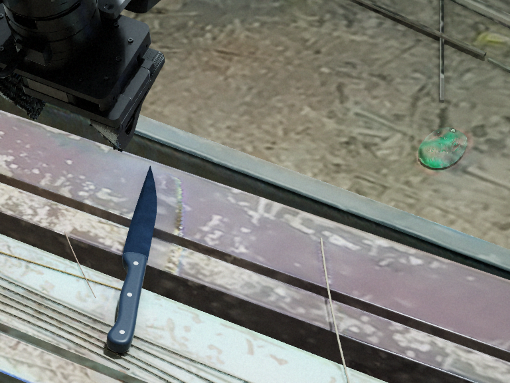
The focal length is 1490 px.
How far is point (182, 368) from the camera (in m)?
1.18
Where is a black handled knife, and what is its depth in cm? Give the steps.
Position in the image: (138, 228)
Endpoints: (122, 256), (147, 261)
Size in the image = √((147 − 122)² + (261 − 256)²) = 25 px
Real size ≈ 2.2 cm
Depth = focal length × real size ÷ size in the image = 1490 × 2.2 ÷ 25 = 131.1 cm
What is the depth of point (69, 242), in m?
1.29
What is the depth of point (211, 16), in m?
2.71
